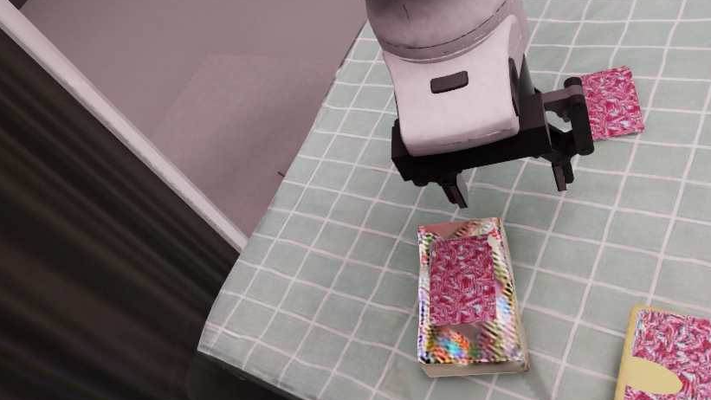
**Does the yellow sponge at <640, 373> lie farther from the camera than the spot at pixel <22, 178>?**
no

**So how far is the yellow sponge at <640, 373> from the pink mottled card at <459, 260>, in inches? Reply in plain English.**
I'd say 7.1 inches.

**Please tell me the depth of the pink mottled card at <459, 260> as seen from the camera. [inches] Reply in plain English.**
Approximately 22.8 inches.

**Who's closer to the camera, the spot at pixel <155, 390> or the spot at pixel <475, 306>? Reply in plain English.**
The spot at pixel <475, 306> sits closer.

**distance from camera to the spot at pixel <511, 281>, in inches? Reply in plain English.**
21.7 inches.

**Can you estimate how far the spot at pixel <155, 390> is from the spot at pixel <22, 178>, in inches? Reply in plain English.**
~9.9 inches

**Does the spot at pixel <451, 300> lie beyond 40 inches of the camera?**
no

